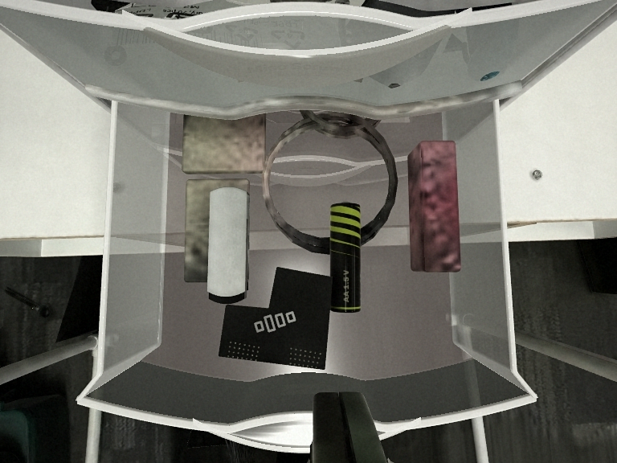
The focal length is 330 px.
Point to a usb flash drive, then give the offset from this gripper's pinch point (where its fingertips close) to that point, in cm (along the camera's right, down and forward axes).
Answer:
(226, 229), offset (-4.7, -5.7, 6.0)

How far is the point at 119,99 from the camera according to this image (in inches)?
4.98

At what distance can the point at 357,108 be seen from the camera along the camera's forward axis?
0.125 metres

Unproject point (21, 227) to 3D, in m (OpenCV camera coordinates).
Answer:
(-0.203, -0.003, 0.236)

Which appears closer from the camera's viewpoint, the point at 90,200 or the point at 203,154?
the point at 203,154

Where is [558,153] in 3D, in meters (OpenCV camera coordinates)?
(0.180, -0.056, 0.241)

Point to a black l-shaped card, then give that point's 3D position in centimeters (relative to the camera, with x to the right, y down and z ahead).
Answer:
[304, 306], at (-0.2, 3.3, 14.7)

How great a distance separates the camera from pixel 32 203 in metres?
0.238

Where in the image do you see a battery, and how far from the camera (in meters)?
(349, 295), 0.147 meters

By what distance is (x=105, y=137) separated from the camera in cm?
24.2

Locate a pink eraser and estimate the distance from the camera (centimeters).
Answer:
(437, 228), 14.8 centimeters

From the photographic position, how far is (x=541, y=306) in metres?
1.060

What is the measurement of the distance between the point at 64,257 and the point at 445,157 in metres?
1.255

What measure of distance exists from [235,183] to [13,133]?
19.8 cm

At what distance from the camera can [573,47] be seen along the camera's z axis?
10.2cm

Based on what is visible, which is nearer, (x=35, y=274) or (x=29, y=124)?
(x=29, y=124)

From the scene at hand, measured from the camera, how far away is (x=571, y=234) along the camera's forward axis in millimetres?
536

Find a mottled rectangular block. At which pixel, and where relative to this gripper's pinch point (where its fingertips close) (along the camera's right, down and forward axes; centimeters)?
(220, 151), offset (-5.3, -9.6, 7.3)

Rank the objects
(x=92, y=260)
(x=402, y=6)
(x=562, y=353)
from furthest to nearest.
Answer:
(x=92, y=260) > (x=562, y=353) > (x=402, y=6)

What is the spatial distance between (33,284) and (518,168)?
1.333m

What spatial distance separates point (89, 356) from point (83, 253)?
0.697m

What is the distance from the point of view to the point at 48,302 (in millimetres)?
1059
